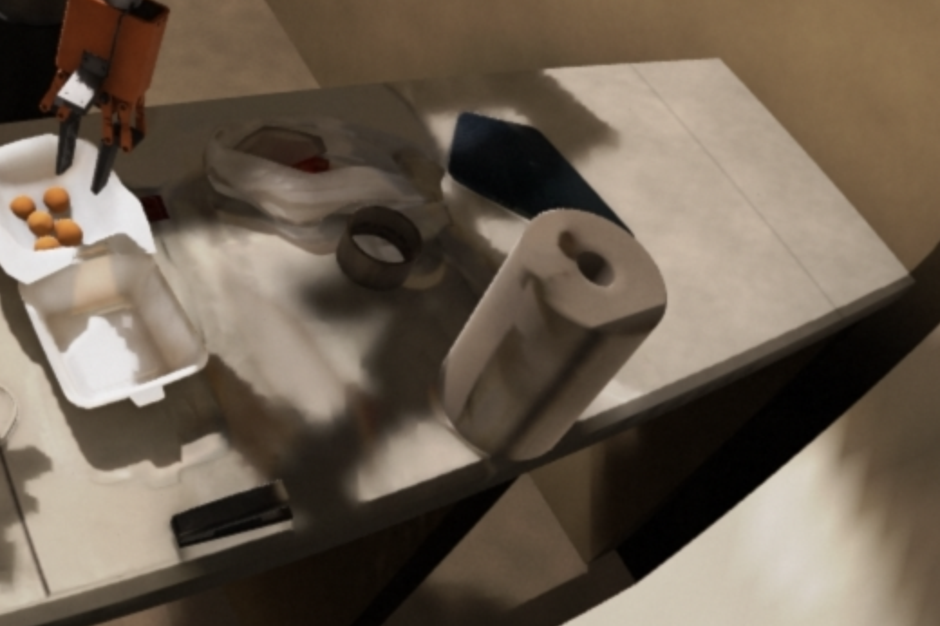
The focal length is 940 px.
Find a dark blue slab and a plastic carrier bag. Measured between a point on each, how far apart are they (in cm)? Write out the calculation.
Dark blue slab: pixel (512, 183), depth: about 120.0 cm
Plastic carrier bag: pixel (282, 138), depth: about 109.3 cm
Difference across the image: about 28.5 cm
Depth difference = 120.0 - 109.3 = 10.7 cm
Distance = sqrt(difference across the image^2 + depth difference^2) = sqrt(28.5^2 + 10.7^2) = 30.4 cm
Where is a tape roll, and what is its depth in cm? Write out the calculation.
Location: (373, 270)
Opposite edges: (359, 285), (397, 210)
Span in the image = sqrt((397 - 359)^2 + (285 - 210)^2) = 84 px
True span: about 9.7 cm
Distance from the camera = focal length * true span / span in the image = 940 * 9.7 / 84 = 108.5 cm
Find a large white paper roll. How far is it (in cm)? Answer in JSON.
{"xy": [532, 359], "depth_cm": 80.9}
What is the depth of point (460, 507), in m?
1.026
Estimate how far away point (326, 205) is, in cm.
101.4
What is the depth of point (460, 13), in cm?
231.2
